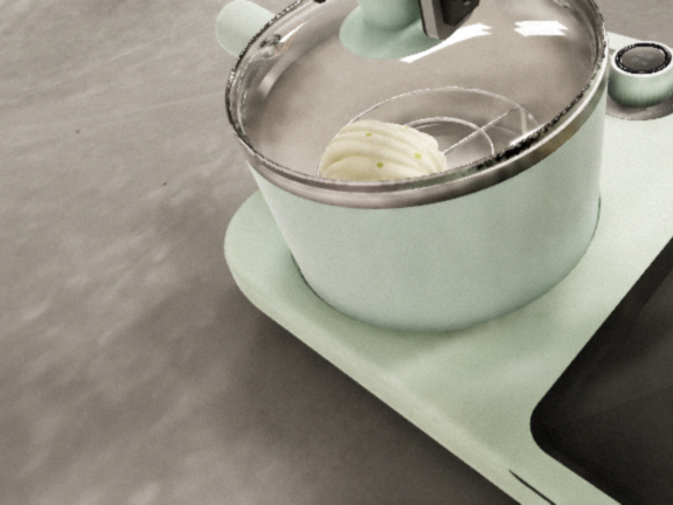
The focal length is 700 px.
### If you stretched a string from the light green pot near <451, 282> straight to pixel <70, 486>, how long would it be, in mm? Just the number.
229

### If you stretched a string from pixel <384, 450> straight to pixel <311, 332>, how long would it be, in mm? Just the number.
68

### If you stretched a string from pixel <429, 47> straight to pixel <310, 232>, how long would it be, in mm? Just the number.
84

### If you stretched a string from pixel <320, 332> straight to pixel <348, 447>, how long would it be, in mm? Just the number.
63

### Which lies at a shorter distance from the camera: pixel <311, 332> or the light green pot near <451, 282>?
light green pot near <451, 282>

